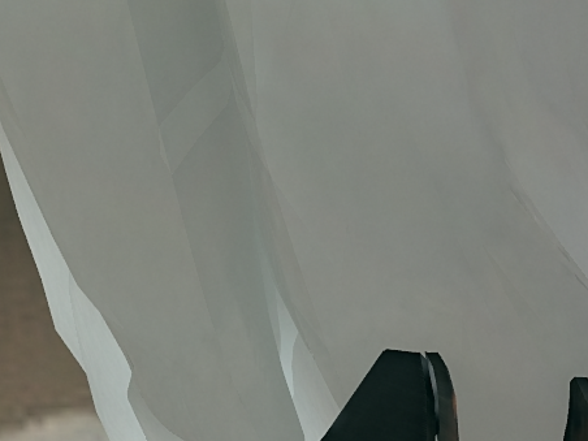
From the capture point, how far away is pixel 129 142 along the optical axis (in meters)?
0.092

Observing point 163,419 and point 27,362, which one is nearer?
point 163,419

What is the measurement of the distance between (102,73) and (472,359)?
37mm

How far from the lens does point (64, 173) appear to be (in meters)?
0.095

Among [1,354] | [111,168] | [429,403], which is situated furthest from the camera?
[1,354]

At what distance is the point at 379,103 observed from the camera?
8.2 centimetres

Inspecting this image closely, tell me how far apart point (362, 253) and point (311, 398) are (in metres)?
0.043

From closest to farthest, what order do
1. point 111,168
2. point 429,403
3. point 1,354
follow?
1. point 429,403
2. point 111,168
3. point 1,354

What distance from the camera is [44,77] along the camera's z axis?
0.093m

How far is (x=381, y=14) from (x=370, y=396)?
0.028 meters

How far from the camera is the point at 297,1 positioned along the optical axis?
83 mm

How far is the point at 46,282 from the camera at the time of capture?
0.492 ft

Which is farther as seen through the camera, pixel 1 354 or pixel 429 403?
pixel 1 354

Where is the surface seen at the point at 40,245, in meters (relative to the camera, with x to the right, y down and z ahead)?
(-0.032, 0.003, 0.146)

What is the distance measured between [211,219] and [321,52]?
18 millimetres

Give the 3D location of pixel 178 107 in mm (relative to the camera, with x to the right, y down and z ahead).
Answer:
(-9, -9, 92)

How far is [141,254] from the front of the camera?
0.094 meters

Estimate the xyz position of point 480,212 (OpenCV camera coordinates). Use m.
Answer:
(0.014, -0.001, 0.082)

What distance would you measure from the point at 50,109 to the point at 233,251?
0.019m

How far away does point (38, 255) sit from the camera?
148 mm

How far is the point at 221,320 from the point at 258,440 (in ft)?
0.035

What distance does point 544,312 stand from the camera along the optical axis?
77mm
